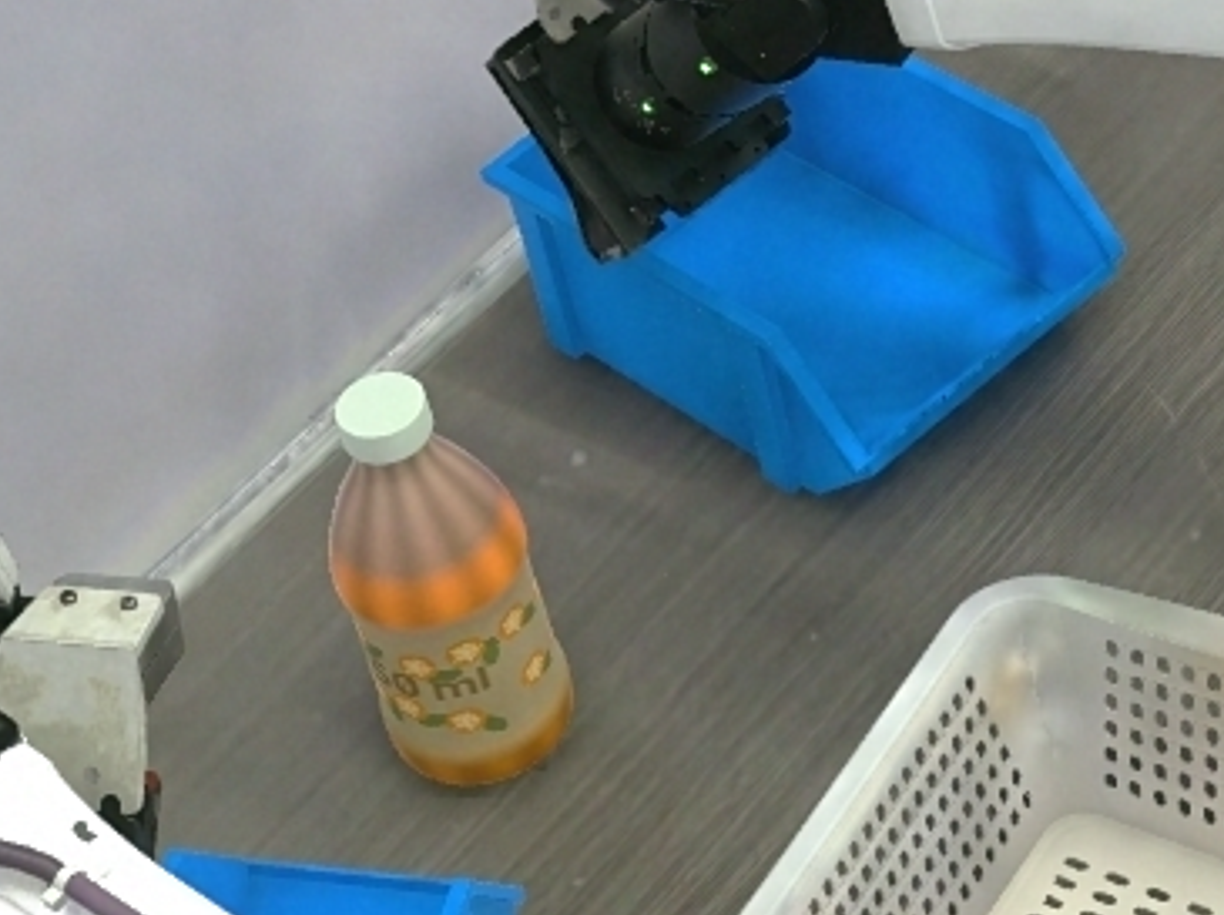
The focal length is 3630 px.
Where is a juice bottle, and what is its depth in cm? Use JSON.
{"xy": [481, 641], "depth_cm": 146.2}
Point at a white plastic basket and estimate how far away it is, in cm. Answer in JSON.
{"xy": [1021, 638], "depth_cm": 139.5}
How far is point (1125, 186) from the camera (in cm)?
168.0
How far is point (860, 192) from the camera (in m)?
1.716
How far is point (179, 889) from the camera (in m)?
0.919
